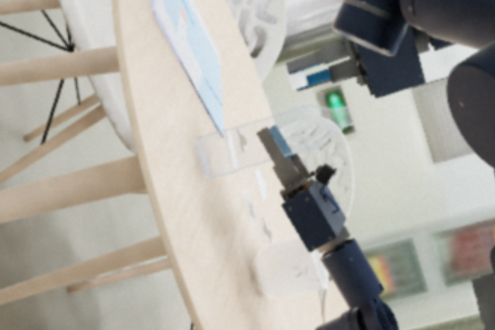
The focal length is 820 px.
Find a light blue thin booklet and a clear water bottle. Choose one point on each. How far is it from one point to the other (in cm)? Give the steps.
Light blue thin booklet: at (178, 28), depth ≈ 121.4 cm
Clear water bottle: at (233, 147), depth ≈ 112.3 cm
Difference in the image plane ≈ 20.4 cm
Depth difference = 121.4 - 112.3 = 9.1 cm
Distance = sqrt(difference in the image plane^2 + depth difference^2) = sqrt(20.4^2 + 9.1^2) = 22.3 cm
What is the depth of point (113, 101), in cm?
185.6
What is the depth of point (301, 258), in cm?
123.5
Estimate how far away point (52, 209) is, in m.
1.146
